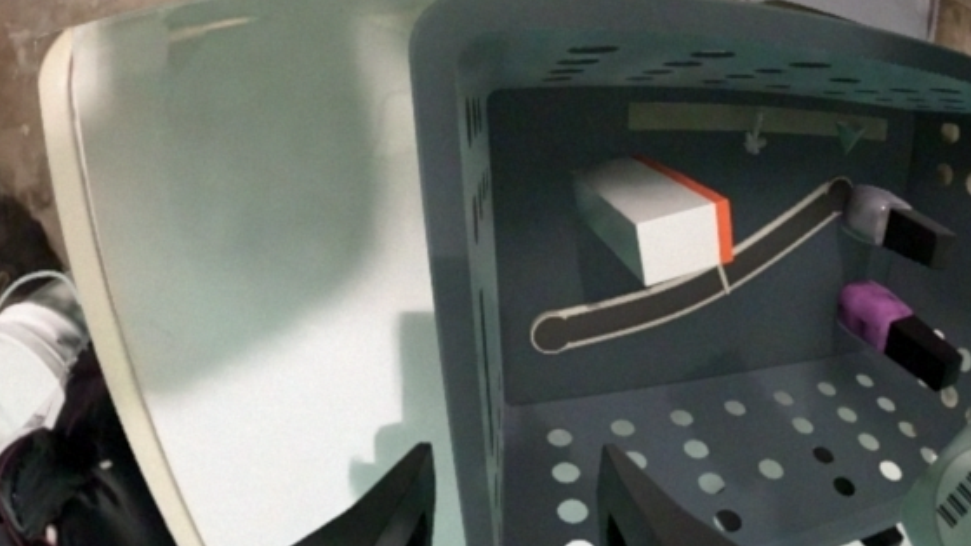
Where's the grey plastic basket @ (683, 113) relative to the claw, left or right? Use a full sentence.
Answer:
Relative to the gripper, the grey plastic basket @ (683, 113) is on the right.
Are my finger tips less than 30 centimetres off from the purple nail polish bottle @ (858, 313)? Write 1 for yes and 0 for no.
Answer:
1
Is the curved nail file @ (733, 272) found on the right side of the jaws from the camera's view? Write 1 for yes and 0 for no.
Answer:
1
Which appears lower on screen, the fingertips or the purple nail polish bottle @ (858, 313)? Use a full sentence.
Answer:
In the 2D image, the fingertips appear lower than the purple nail polish bottle @ (858, 313).
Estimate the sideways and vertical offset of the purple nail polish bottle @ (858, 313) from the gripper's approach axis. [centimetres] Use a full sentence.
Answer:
The in-plane displacement from the gripper axis to the purple nail polish bottle @ (858, 313) amounts to 17.7 centimetres to the right and 2.8 centimetres down.
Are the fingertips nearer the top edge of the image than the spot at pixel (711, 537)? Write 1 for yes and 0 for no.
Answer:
1.
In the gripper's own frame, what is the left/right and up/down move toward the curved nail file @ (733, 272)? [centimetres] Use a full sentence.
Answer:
The alignment correction needed for the curved nail file @ (733, 272) in the gripper's frame is 10.2 centimetres to the right and 1.0 centimetres down.
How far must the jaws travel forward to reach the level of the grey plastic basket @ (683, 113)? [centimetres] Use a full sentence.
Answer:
Moving straight along its axis, the tool tip reaches the level of the grey plastic basket @ (683, 113) after 13.7 centimetres.
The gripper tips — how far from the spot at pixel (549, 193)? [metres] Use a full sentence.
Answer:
Right now, the spot at pixel (549, 193) is 0.131 metres from the gripper tips.
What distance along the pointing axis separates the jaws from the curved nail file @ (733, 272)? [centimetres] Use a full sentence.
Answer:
The forward offset of the curved nail file @ (733, 272) from the gripper's fingertips along the approach axis is 13.9 centimetres.
